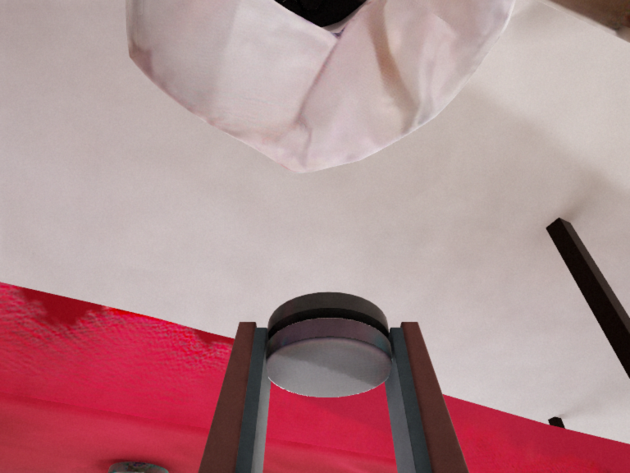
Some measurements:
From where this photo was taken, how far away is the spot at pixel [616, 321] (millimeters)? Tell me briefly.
Estimated at 874 millimeters.
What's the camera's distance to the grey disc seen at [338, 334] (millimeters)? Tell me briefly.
About 95 millimeters from the camera.
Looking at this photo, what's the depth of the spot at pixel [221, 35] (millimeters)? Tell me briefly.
Close to 383 millimeters.
